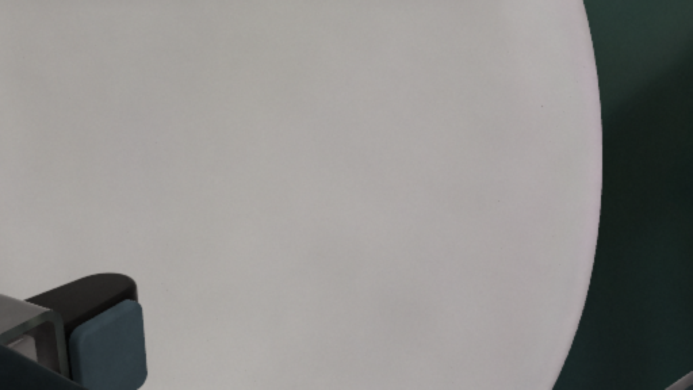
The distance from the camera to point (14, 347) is 11.9 cm.
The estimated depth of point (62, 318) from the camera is 13.2 cm.
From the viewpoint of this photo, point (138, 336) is 14.5 cm away.
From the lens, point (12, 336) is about 11.8 cm away.
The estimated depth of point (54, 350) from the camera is 12.8 cm.
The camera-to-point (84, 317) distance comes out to 13.4 cm.
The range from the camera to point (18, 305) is 12.5 cm.
